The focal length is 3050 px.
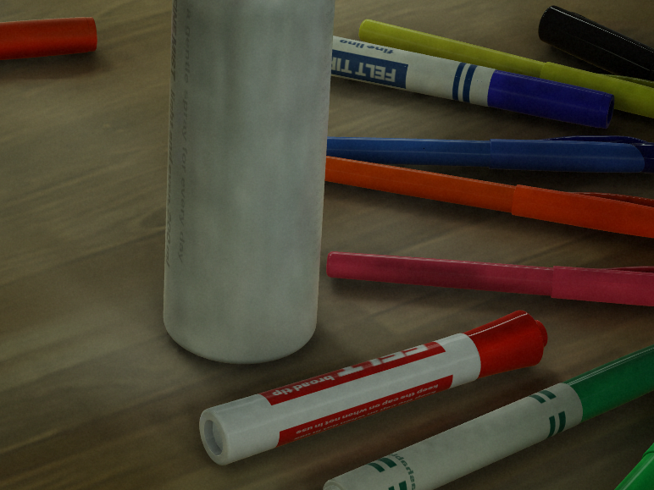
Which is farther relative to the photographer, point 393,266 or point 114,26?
point 114,26

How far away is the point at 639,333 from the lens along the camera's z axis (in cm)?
98.9

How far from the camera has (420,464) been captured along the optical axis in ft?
2.94

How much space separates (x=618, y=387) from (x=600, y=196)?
122mm

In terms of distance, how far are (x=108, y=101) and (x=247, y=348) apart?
0.18m

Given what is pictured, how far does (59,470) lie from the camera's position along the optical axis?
908mm

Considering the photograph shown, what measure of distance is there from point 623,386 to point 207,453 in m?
0.13

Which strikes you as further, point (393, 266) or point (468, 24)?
point (468, 24)

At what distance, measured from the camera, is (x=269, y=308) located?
95.0 cm

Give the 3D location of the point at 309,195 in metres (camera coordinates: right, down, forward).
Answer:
(-0.005, -0.015, 0.939)

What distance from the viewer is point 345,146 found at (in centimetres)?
106.8

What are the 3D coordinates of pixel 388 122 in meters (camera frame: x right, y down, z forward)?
(0.022, -0.044, 1.104)

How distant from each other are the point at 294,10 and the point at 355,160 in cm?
16.5

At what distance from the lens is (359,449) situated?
36.40 inches

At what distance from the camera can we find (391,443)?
92.9 cm

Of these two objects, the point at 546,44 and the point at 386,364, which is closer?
the point at 386,364

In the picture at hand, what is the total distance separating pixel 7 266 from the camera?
3.300 feet
